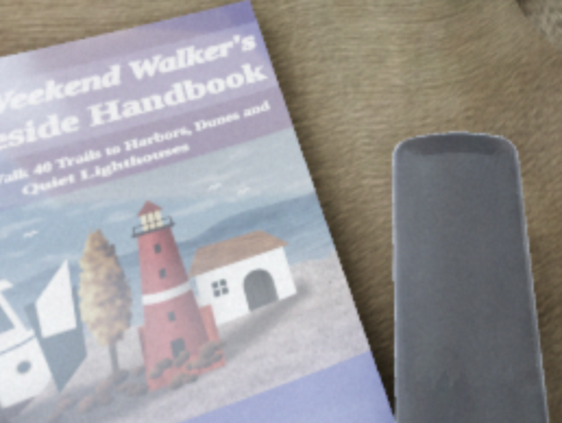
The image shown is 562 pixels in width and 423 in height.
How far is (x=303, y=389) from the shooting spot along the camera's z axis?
7.27 inches

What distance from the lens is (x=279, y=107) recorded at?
24.9 centimetres

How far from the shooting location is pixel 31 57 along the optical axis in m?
0.292

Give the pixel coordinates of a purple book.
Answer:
(151, 188)

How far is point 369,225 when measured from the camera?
0.736 feet

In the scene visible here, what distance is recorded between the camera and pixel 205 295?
0.700 ft

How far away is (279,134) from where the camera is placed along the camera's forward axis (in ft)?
0.793

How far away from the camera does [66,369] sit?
212 millimetres

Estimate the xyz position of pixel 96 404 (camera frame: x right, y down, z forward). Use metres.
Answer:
(-0.057, 0.067, 0.202)

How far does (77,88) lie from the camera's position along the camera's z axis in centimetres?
27.8
